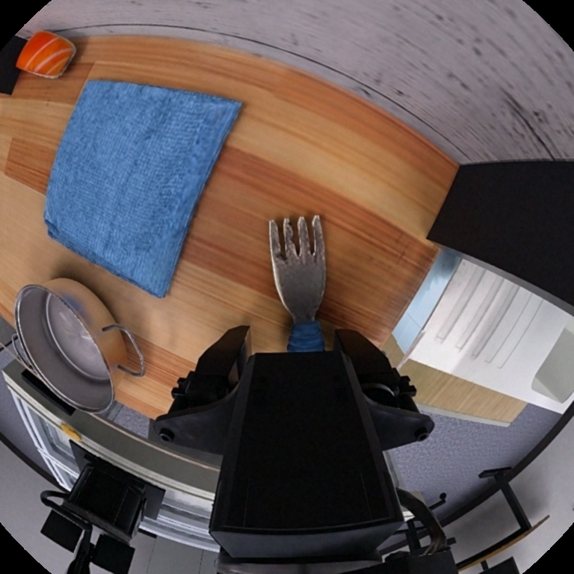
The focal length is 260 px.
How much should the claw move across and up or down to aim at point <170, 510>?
left 8.1 in, down 15.4 in
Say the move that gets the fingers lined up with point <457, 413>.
right 9.6 in, down 7.4 in
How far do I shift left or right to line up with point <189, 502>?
left 6.7 in
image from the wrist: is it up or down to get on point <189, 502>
down
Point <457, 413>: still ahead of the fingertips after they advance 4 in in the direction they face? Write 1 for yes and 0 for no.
0
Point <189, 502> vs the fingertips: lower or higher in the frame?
lower
